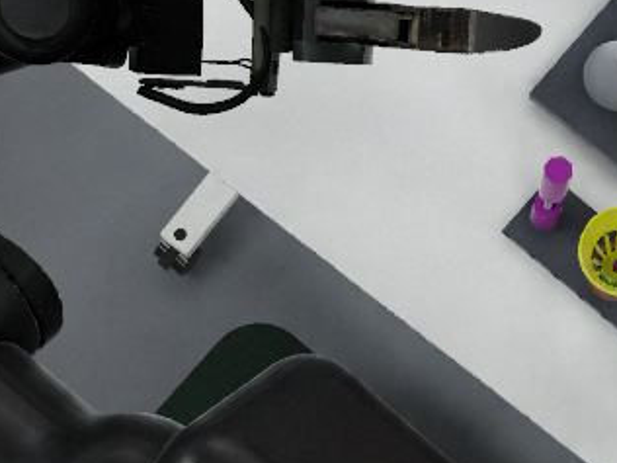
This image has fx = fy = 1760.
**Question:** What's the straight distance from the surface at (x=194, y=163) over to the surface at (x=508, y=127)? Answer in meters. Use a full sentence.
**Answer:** The actual distance between the surface at (x=194, y=163) and the surface at (x=508, y=127) is close to 0.88 meters.

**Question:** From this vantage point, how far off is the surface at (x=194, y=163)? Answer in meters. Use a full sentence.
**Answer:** The distance from the camera to the surface at (x=194, y=163) is 2.22 meters.

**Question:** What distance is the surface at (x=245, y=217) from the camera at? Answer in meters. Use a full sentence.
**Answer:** In camera coordinates, the surface at (x=245, y=217) has a depth of 2.20 meters.

